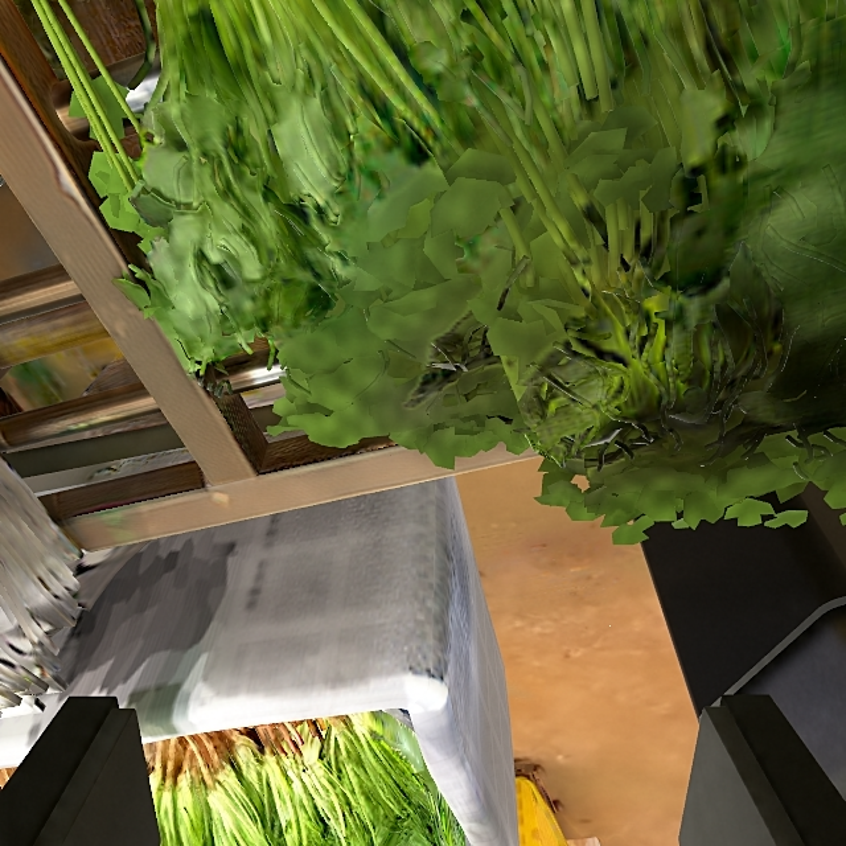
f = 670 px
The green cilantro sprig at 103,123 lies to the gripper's left.
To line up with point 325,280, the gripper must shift left.
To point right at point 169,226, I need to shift nine centimetres left and six centimetres up.
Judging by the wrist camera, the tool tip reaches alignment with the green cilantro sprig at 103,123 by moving up.
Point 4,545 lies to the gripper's left.
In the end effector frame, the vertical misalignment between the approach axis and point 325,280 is four centimetres up.
